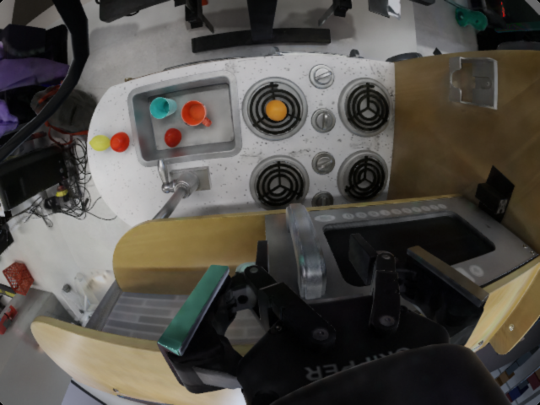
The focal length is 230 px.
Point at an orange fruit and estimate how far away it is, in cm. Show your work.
Location: (272, 107)
Edge pixels: (265, 110), (286, 110)
Apparent size = 286 - 265 = 21 px
Actual size ≈ 3.9 cm
Distance = focal length * actual size / apparent size = 230 * 3.9 / 21 = 42.7 cm
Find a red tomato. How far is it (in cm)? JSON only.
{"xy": [120, 140], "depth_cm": 42.1}
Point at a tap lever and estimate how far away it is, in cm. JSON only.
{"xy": [164, 172], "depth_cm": 44.5}
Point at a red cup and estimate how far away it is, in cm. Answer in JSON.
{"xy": [192, 117], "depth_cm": 50.6}
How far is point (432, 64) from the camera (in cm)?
28.8
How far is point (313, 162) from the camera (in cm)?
49.6
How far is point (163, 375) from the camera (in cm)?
13.3
